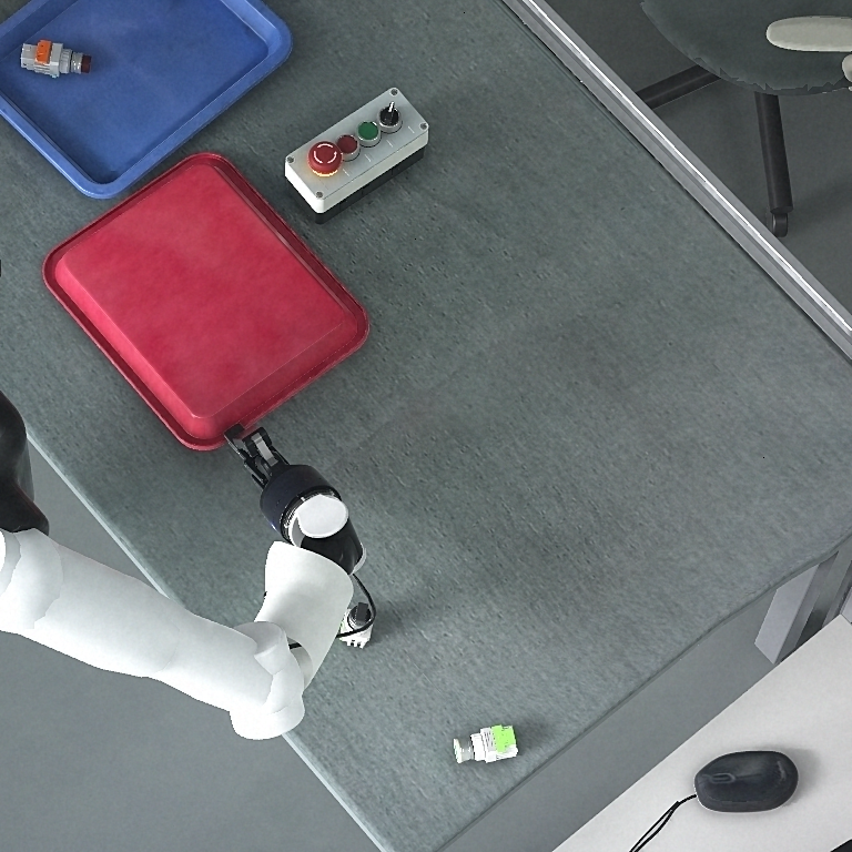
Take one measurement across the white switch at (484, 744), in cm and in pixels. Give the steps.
Actual size ~ 6.4 cm
Edge pixels: (454, 752), (514, 738)
Size in pixels = sqrt((514 - 454)**2 + (752 - 738)**2) = 62 px
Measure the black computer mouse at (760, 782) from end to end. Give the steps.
Actual size ~ 11.3 cm
Edge pixels: (694, 782), (797, 782)
Size in pixels = 797 - 694 = 103 px
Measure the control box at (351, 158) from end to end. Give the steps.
Actual size ~ 17.1 cm
Edge pixels: (294, 197), (420, 114)
Size in pixels = sqrt((420 - 294)**2 + (197 - 114)**2) = 151 px
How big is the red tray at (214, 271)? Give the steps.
Actual size ~ 25.7 cm
Edge pixels: (120, 371), (289, 226)
Size in pixels = sqrt((289 - 120)**2 + (371 - 226)**2) = 223 px
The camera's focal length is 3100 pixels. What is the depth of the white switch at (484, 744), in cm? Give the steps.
Distance from the camera = focal length * actual size / size in pixels = 3100 * 6.4 / 62 = 320.0 cm
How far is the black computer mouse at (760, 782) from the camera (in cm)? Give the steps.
Distance from the camera = focal length * actual size / size in pixels = 3100 * 11.3 / 103 = 340.1 cm
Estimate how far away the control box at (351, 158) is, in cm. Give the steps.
Distance from the camera = focal length * actual size / size in pixels = 3100 * 17.1 / 151 = 351.1 cm
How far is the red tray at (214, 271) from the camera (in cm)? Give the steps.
Distance from the camera = focal length * actual size / size in pixels = 3100 * 25.7 / 223 = 357.3 cm
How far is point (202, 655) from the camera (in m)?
2.926
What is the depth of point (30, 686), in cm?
406.9
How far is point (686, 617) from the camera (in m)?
3.363
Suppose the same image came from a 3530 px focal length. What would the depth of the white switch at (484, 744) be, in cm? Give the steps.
Distance from the camera = focal length * actual size / size in pixels = 3530 * 6.4 / 62 = 364.4 cm
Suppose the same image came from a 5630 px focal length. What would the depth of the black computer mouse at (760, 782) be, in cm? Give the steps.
Distance from the camera = focal length * actual size / size in pixels = 5630 * 11.3 / 103 = 617.7 cm
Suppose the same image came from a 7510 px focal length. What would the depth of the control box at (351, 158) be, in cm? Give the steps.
Distance from the camera = focal length * actual size / size in pixels = 7510 * 17.1 / 151 = 850.5 cm
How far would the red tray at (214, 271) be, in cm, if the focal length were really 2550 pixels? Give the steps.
Distance from the camera = focal length * actual size / size in pixels = 2550 * 25.7 / 223 = 293.9 cm
